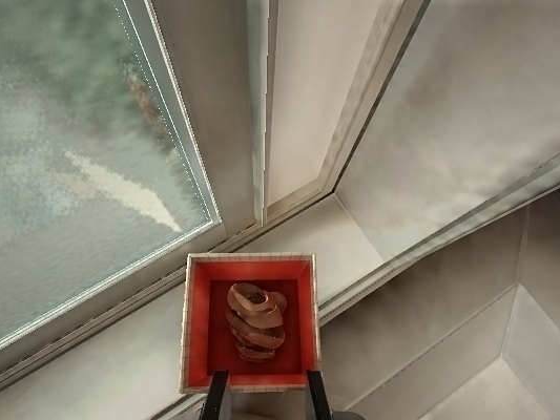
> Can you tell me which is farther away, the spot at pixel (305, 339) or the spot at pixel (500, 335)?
The spot at pixel (500, 335)
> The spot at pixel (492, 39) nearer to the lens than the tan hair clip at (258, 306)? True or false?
True
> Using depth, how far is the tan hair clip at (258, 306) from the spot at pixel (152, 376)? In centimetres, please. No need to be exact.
10 centimetres
